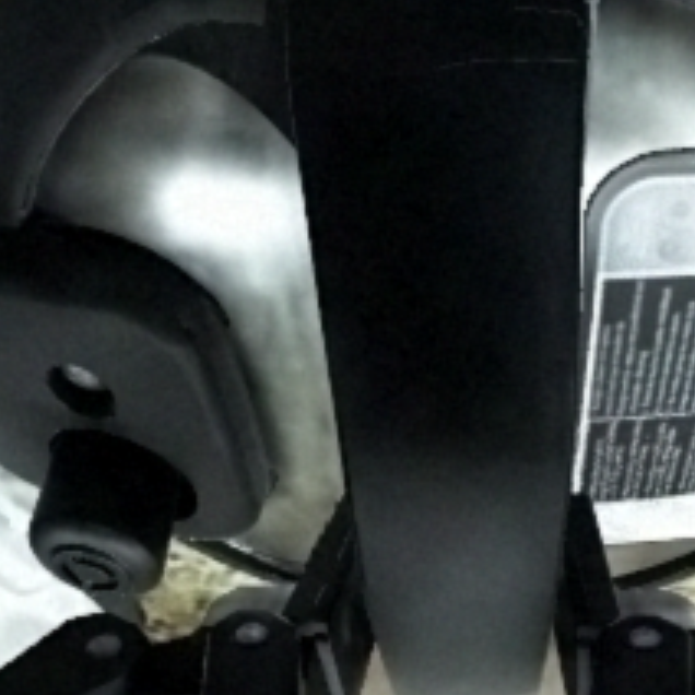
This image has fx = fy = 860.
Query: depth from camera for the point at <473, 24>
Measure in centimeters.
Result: 9 centimeters
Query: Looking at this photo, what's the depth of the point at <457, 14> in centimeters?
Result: 9 centimeters
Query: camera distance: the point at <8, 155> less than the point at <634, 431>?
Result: Yes
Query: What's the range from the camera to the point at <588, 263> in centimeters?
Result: 13 centimeters
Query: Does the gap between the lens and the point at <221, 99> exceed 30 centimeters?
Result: No
